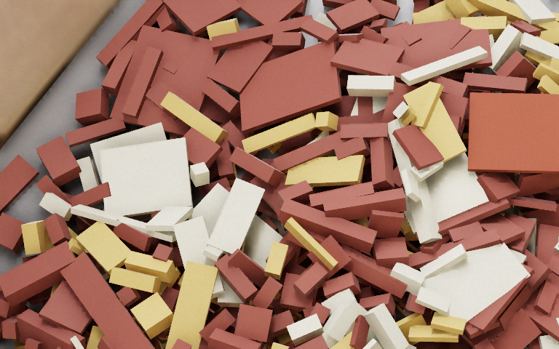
the point at x=242, y=203 depth (centimeters) = 50.8
the point at x=378, y=239 depth from viewpoint (centimeters) = 50.3
true distance the point at x=242, y=203 to the point at x=36, y=129 (centimeters) = 9.6
estimated 3D distance, the point at x=378, y=239 to the point at x=211, y=347 (centimeters) = 6.5
the point at x=281, y=19 observed depth (centimeters) = 54.9
